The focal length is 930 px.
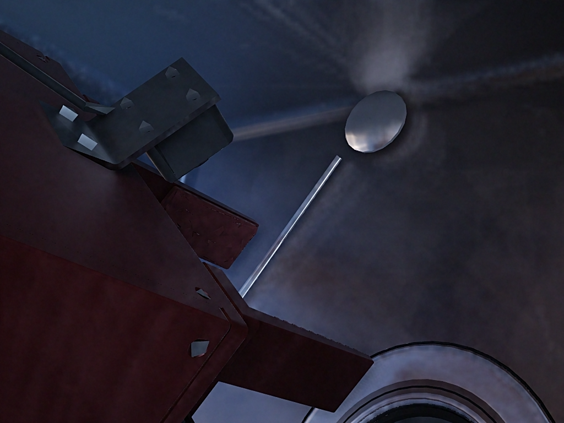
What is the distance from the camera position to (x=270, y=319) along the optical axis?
10.63 inches

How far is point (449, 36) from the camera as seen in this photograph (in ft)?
1.012

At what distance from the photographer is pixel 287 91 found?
0.373m

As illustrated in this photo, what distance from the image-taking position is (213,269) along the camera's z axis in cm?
24.8

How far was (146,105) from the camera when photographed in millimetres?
269

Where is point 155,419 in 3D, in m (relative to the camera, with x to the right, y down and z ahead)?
(-0.029, 0.048, 0.216)

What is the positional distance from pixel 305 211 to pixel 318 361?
9.1cm

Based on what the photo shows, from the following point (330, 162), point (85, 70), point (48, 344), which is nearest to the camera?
point (48, 344)

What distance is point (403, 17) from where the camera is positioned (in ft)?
0.996

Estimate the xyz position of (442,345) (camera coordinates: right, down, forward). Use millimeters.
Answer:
(51, 43, 298)

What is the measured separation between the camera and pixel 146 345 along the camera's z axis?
203mm

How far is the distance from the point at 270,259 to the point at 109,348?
17.4cm

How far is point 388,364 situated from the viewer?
12.17 inches

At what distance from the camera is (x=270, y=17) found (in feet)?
1.053

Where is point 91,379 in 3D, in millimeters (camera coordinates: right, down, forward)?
(-41, 36, 201)

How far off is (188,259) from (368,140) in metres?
0.133

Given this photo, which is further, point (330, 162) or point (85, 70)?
point (85, 70)

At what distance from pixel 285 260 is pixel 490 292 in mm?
95

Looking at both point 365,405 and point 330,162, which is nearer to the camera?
point 365,405

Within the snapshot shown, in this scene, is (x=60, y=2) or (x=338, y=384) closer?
(x=338, y=384)

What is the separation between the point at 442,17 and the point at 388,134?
0.181 feet

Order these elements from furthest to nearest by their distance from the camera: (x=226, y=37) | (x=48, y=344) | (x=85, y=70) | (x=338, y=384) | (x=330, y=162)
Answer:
1. (x=85, y=70)
2. (x=330, y=162)
3. (x=226, y=37)
4. (x=338, y=384)
5. (x=48, y=344)
